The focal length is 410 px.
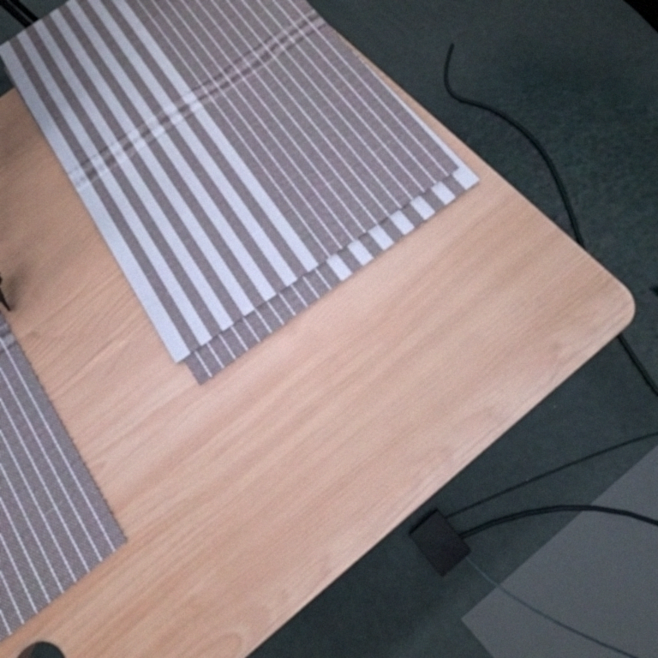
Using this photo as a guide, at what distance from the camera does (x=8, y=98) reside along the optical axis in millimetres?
452

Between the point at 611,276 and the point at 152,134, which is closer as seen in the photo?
the point at 611,276

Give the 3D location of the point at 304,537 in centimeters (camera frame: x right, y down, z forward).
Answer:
(-1.9, 16.1, 31.3)

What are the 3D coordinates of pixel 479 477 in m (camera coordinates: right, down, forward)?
(0.324, 0.320, 0.874)

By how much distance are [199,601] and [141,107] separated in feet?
1.506

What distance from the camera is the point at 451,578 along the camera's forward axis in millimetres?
838

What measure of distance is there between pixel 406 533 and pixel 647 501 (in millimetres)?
491

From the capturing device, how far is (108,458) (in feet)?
1.132

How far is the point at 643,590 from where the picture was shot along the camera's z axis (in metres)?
0.793

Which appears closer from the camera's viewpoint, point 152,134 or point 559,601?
point 152,134

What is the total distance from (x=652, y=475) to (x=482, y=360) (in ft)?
2.601

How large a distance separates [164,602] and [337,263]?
30.4cm

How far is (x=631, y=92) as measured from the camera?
1032 millimetres

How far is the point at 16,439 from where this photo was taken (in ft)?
1.171

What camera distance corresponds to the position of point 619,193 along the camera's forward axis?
97.8 cm

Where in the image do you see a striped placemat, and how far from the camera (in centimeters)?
[236, 346], 35.1 centimeters

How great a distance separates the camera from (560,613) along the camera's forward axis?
800 mm
